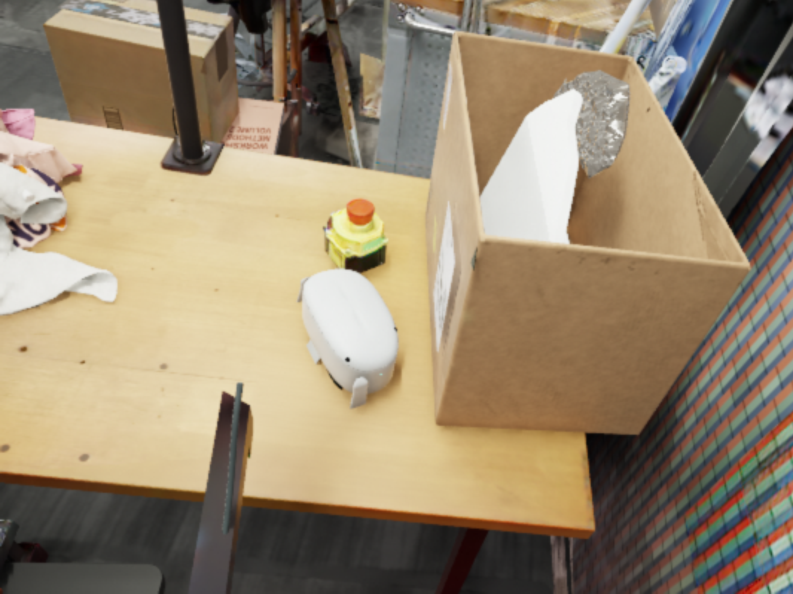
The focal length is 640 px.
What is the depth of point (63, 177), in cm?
95.2
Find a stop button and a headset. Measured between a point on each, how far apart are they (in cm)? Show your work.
Stop button: pixel (354, 241), depth ≈ 87.7 cm
Headset: pixel (359, 340), depth ≈ 76.2 cm
Gap in the image plane ≈ 12.9 cm
Depth gap = 87.7 - 76.2 = 11.5 cm
Distance = √(gap in the image plane² + depth gap²) = √(12.9² + 11.5²) = 17.3 cm
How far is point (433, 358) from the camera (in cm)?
83.8
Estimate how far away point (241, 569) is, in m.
1.45
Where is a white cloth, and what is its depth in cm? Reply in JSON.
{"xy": [17, 289], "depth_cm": 79.7}
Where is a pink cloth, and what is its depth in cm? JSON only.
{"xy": [12, 119], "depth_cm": 88.0}
